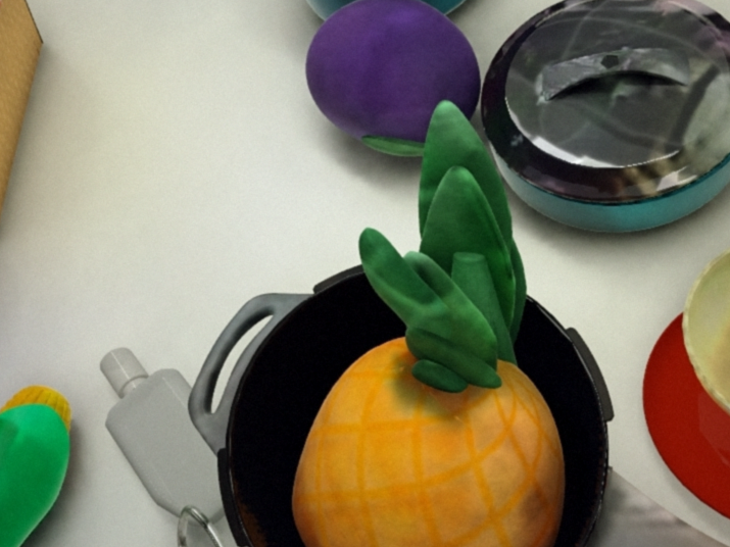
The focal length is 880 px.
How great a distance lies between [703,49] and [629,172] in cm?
6.5

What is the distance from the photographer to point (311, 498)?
10.20 inches

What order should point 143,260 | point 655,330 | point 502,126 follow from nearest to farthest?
point 655,330, point 502,126, point 143,260

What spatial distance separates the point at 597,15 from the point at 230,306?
207 millimetres

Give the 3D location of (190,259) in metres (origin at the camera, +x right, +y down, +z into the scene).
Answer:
(-0.084, -0.007, 0.422)

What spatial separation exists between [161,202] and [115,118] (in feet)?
0.233

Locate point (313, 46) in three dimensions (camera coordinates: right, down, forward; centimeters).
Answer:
(-2.3, -10.3, 39.9)

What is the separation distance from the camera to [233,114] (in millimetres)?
460

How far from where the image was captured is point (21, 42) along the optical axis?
0.502 metres

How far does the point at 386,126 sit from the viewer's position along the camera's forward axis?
1.256 ft

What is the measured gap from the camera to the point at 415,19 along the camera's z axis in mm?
375

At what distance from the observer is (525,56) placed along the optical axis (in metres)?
0.377

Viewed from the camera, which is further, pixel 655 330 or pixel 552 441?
pixel 655 330

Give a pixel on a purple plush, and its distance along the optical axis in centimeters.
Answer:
[367, 90], 37.8 centimeters

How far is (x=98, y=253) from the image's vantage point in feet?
1.443

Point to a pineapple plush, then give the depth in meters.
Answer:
(448, 463), 0.233 meters

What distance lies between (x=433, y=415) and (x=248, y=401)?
6.8cm

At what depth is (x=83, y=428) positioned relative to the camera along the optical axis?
393 mm

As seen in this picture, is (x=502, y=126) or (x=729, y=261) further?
(x=502, y=126)
